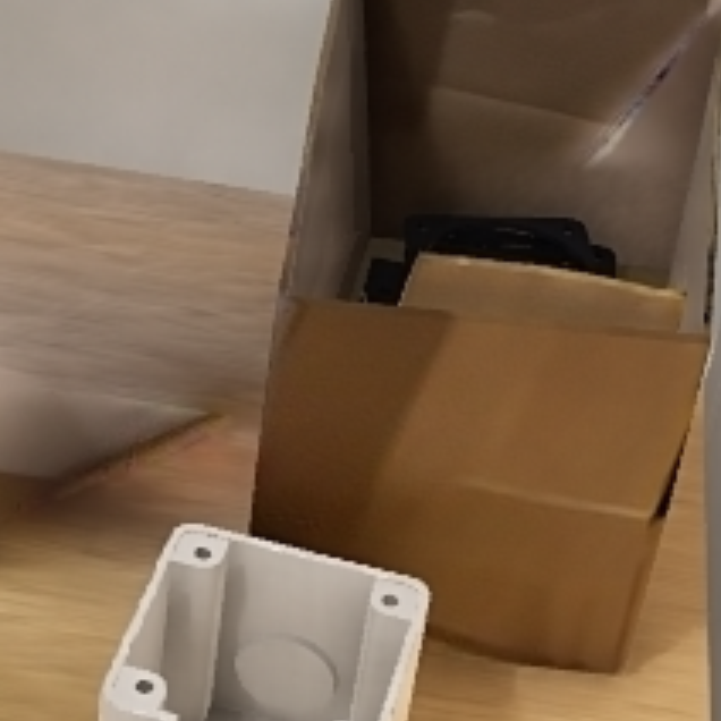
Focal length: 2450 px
The point at (300, 539) sits 54.7 cm from the camera.
Depth-wise, of the cardboard box near (440, 25) and the point at (518, 654), the nearer is the point at (518, 654).
A string stretched from the cardboard box near (440, 25) to the point at (552, 226) would measure 6.4 cm.
From the viewpoint of this photo, the point at (668, 90) is 66.1 cm away.
Between the point at (501, 317) and the point at (328, 641), the distance is 8.0 cm.
